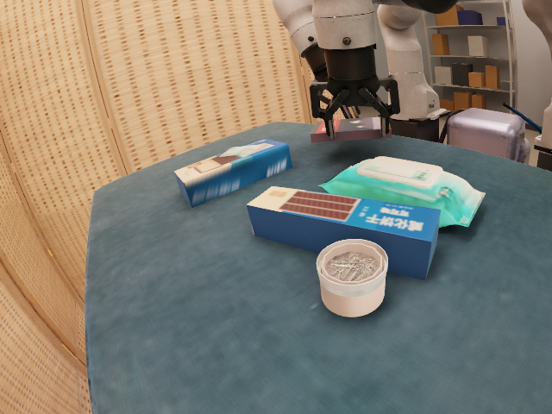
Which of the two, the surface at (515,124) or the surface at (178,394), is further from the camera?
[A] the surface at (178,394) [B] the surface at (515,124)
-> B
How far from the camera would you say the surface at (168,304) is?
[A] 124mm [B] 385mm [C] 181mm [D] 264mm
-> D
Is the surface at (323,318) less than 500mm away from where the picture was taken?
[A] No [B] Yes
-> B
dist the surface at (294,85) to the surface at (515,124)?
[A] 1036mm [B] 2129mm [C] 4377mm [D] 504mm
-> A
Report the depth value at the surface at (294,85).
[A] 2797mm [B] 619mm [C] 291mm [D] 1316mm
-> D
